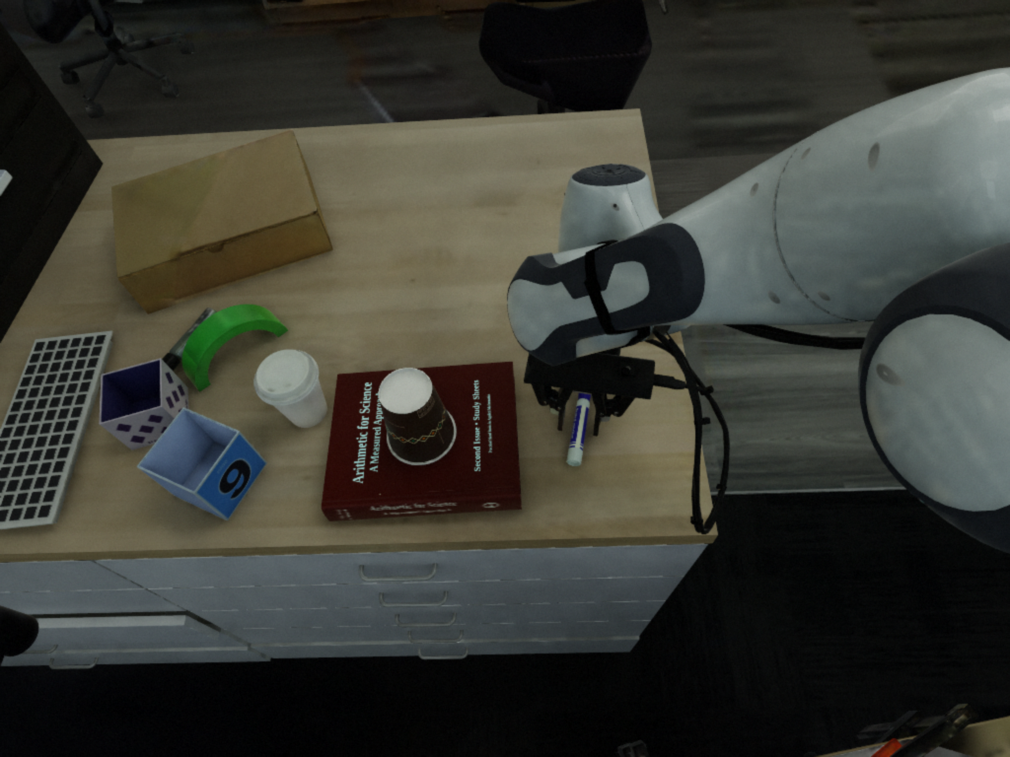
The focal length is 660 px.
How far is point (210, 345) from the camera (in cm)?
90.4
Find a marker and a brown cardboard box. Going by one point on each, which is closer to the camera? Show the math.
Marker: pixel (576, 453), depth ~ 83.3 cm
Brown cardboard box: pixel (194, 203), depth ~ 102.9 cm
Depths: 83.3 < 102.9
Closer: marker
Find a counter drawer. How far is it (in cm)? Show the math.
Location: (403, 619)
Edges: (209, 621), (657, 611)
Span in the image = sqrt((657 - 209)**2 + (621 - 611)**2) = 448 px
Physical span ~ 79.0 cm
Distance from the camera = focal length * physical span / span in the image = 660 * 79.0 / 448 = 116.4 cm
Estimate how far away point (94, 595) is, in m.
1.01
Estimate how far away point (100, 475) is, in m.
0.88
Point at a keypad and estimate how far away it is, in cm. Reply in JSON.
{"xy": [41, 459], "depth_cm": 87.8}
